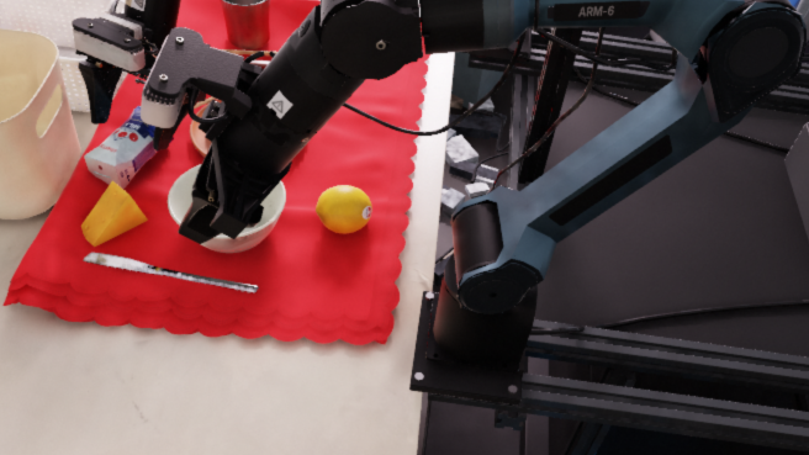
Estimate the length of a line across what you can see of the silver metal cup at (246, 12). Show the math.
Actual size: about 6.3 cm
Endpoints: (223, 12), (268, 12)
Apparent size = 268 - 223 = 45 px
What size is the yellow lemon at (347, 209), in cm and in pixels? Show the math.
Actual size: about 6.5 cm
Endpoints: (316, 209), (372, 209)
Apparent size = 372 - 316 = 56 px
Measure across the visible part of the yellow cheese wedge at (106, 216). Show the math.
Actual size: about 6.8 cm
Endpoints: (83, 234), (133, 198)
Apparent size = sqrt((133 - 83)^2 + (234 - 198)^2) = 62 px
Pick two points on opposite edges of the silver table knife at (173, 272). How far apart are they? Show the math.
Actual size: about 19.4 cm
Endpoints: (86, 256), (258, 288)
Apparent size = sqrt((258 - 86)^2 + (288 - 256)^2) = 175 px
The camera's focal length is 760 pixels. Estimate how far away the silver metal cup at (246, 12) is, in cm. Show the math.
Distance from the camera = focal length * actual size / apparent size = 760 * 6.3 / 45 = 106.4 cm
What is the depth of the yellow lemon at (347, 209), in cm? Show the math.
Distance from the camera = focal length * actual size / apparent size = 760 * 6.5 / 56 = 88.2 cm
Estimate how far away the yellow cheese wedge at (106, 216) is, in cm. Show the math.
Distance from the camera = focal length * actual size / apparent size = 760 * 6.8 / 62 = 83.4 cm
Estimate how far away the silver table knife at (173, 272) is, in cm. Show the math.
Distance from the camera = focal length * actual size / apparent size = 760 * 19.4 / 175 = 84.3 cm
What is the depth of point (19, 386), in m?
0.733
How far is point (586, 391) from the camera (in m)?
0.782
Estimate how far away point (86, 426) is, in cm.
71.4
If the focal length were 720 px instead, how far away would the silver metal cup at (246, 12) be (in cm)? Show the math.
Distance from the camera = focal length * actual size / apparent size = 720 * 6.3 / 45 = 100.8 cm
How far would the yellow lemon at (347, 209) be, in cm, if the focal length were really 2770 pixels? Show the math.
Distance from the camera = focal length * actual size / apparent size = 2770 * 6.5 / 56 = 321.5 cm
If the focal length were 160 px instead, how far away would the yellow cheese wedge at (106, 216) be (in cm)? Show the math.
Distance from the camera = focal length * actual size / apparent size = 160 * 6.8 / 62 = 17.5 cm
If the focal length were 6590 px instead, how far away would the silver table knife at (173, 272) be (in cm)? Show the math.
Distance from the camera = focal length * actual size / apparent size = 6590 * 19.4 / 175 = 730.5 cm
